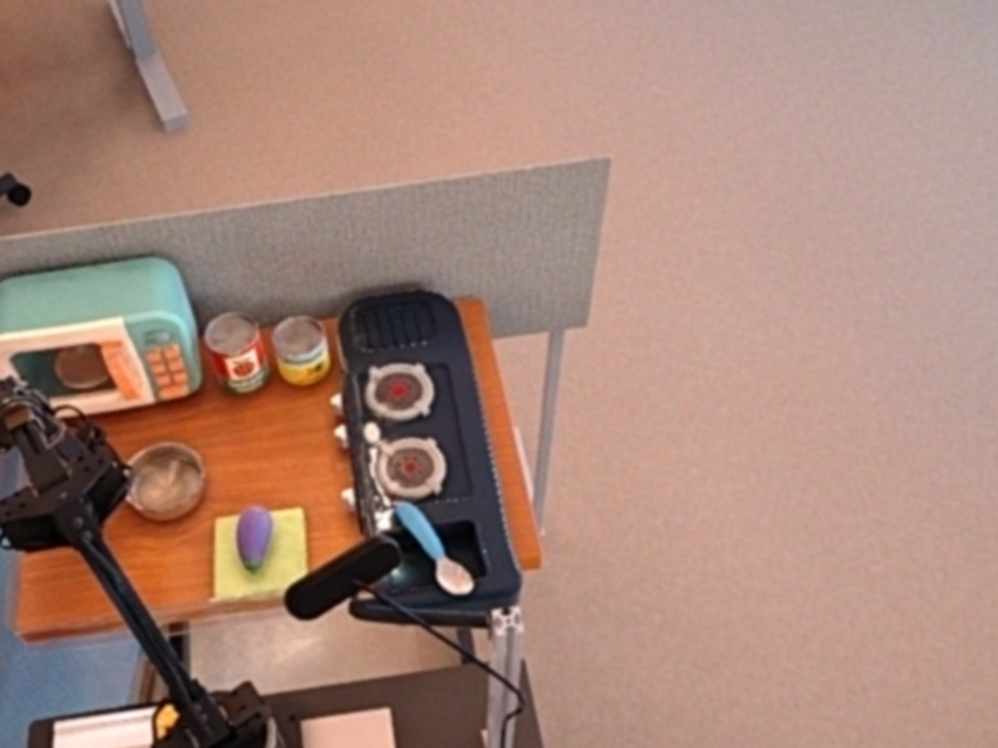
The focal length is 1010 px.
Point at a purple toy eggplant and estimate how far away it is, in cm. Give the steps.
Pixel: (253, 553)
Endpoints: (243, 566), (260, 507)
Apparent span = sqrt((260 - 243)^2 + (566 - 507)^2) = 61 px
Real span: about 6.8 cm
Depth = focal length * real span / apparent span = 1010 * 6.8 / 61 = 112.6 cm
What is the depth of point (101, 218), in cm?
252.5
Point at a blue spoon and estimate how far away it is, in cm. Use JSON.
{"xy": [459, 580], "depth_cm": 107.1}
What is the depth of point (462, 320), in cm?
127.8
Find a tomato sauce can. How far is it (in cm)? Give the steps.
Pixel: (249, 379)
Endpoints: (216, 374), (267, 362)
Apparent span = sqrt((267 - 216)^2 + (374 - 362)^2) = 52 px
Real span: about 6.5 cm
Depth = focal length * real span / apparent span = 1010 * 6.5 / 52 = 126.2 cm
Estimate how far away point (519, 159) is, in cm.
256.0
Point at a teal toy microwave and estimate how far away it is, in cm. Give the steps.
Pixel: (91, 319)
Endpoints: (80, 267), (101, 411)
Apparent span = sqrt((101 - 80)^2 + (411 - 267)^2) = 146 px
Real span: about 18.0 cm
Depth = focal length * real span / apparent span = 1010 * 18.0 / 146 = 124.5 cm
